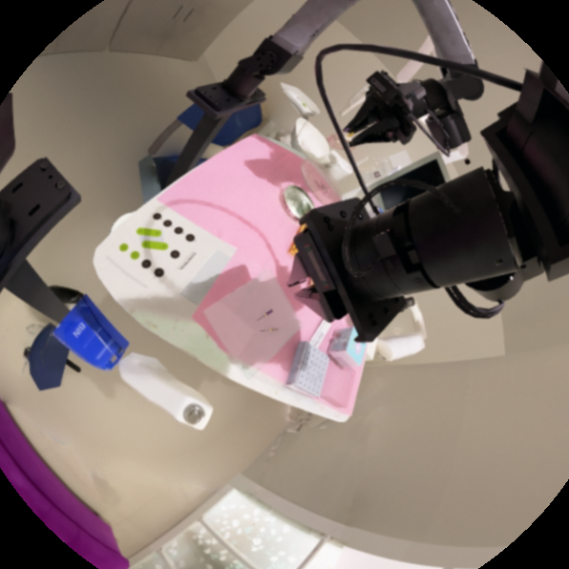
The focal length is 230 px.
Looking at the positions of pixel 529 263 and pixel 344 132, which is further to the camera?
pixel 344 132

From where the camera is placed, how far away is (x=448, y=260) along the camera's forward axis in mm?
93

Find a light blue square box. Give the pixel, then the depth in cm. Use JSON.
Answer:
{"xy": [342, 349], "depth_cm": 32.4}

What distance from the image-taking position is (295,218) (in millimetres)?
369

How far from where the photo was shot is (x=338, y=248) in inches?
6.11

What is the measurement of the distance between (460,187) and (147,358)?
312mm

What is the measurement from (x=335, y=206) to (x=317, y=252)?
40mm

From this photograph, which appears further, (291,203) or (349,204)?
(291,203)

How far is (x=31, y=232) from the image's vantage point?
0.120 metres

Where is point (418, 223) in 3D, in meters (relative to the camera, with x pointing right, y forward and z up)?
(0.067, 0.101, 0.031)

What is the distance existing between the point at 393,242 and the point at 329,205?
6.4 centimetres

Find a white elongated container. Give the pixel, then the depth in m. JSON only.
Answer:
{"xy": [156, 374], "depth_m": 0.220}

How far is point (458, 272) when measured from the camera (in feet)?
0.306

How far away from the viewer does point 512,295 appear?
125 mm

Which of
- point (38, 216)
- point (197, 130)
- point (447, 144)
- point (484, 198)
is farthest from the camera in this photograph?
point (197, 130)

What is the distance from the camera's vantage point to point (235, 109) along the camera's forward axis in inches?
14.04

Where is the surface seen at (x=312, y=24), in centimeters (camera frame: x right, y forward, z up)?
(4.2, 20.6, 41.9)

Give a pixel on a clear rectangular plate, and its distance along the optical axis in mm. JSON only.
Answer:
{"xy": [249, 307], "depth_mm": 270}

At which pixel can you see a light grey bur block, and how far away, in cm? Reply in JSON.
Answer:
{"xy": [306, 355], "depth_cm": 29.1}

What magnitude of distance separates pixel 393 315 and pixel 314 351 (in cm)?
15.1

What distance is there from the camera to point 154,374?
0.720 ft
